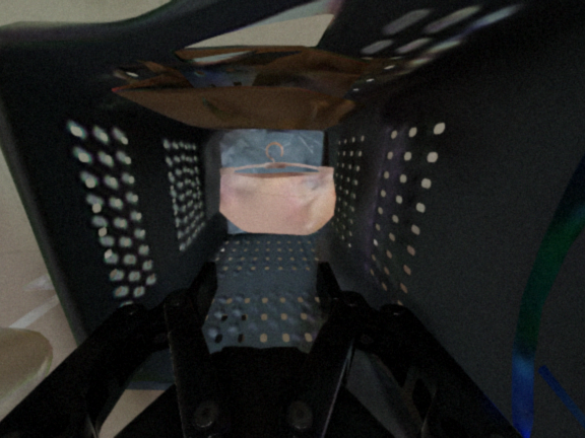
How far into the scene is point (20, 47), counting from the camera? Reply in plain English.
0.155 m from the camera.
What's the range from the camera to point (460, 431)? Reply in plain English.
That's 0.065 m.
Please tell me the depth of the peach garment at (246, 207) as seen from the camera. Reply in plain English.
Looks like 0.586 m.
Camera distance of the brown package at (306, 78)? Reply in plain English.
Estimated at 0.244 m.
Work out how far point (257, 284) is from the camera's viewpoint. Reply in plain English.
Estimated at 0.455 m.
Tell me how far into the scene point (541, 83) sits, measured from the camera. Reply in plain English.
Approximately 0.181 m.
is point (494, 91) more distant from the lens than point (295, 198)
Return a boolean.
false
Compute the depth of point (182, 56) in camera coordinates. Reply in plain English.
I'd say 0.198 m.
